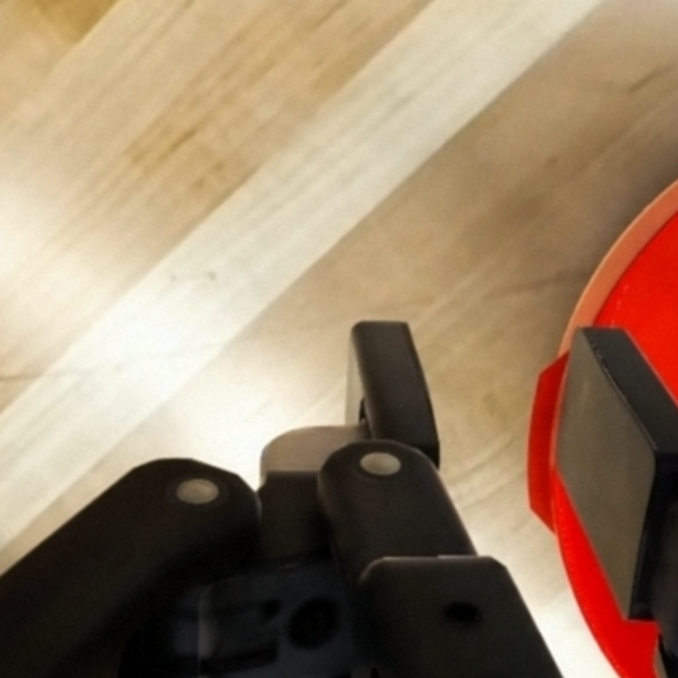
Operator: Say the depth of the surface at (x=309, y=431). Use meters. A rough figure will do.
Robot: 0.14m
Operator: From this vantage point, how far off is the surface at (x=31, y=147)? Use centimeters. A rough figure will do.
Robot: 30cm
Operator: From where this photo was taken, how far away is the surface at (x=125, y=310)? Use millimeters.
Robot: 309mm
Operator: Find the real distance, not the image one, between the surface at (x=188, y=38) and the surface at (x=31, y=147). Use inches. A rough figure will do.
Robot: 2in
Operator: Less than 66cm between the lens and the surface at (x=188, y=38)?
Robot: yes
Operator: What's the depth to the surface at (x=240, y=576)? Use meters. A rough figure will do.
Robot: 0.11m
